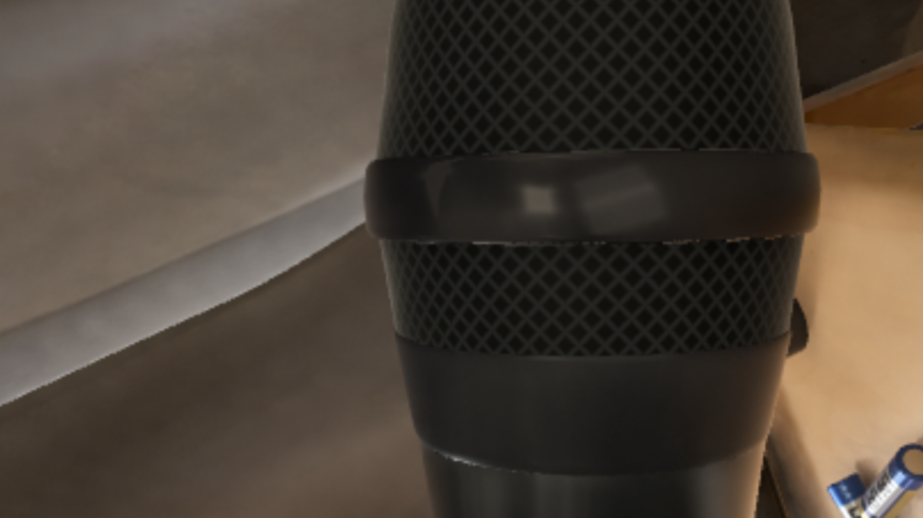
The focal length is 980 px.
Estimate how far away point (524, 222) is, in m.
0.089
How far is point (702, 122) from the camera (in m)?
0.090
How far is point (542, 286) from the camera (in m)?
0.091
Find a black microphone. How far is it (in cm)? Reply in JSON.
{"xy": [570, 252], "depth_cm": 9.0}
